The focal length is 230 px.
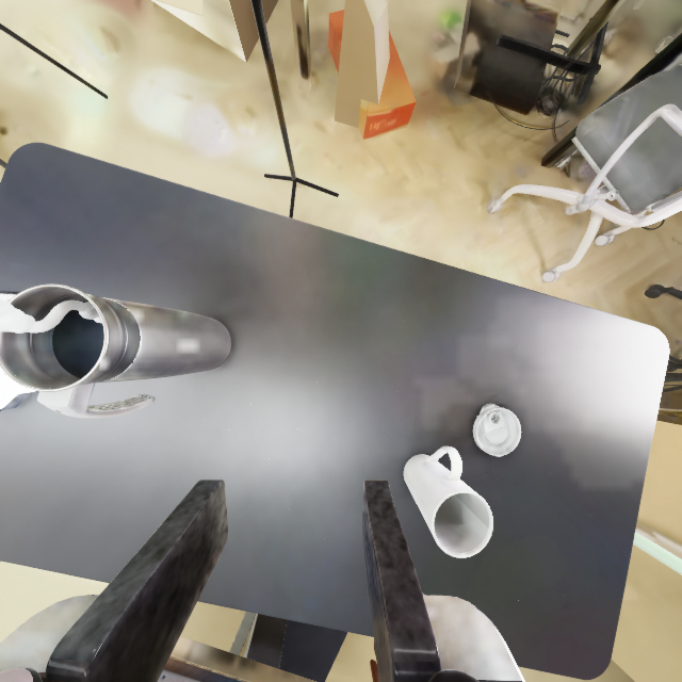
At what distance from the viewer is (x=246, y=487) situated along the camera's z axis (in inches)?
15.99

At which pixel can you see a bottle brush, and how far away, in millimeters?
(13, 315), 158 millimeters

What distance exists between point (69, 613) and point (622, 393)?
741mm

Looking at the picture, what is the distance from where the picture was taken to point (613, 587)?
44.5cm

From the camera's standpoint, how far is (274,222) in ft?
1.40

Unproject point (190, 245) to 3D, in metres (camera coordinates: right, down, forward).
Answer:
(-0.270, -0.171, 0.415)

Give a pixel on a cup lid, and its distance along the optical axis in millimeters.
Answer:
(493, 429), 430 millimeters

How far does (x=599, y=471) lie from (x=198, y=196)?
92.0 cm

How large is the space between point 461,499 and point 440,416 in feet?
0.42

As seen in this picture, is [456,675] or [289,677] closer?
[456,675]

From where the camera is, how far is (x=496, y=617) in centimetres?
42.7

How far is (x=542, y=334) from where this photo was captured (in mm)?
454

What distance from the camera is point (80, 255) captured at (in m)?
0.40

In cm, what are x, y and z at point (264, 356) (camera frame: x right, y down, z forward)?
(-13.7, 2.8, 41.6)

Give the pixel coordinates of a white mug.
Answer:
(467, 517)

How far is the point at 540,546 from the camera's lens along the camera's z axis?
0.44 meters

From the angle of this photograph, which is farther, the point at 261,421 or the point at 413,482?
the point at 261,421

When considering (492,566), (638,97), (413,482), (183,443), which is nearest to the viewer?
(413,482)

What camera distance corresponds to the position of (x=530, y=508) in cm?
43.9

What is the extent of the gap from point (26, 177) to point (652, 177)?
1669mm
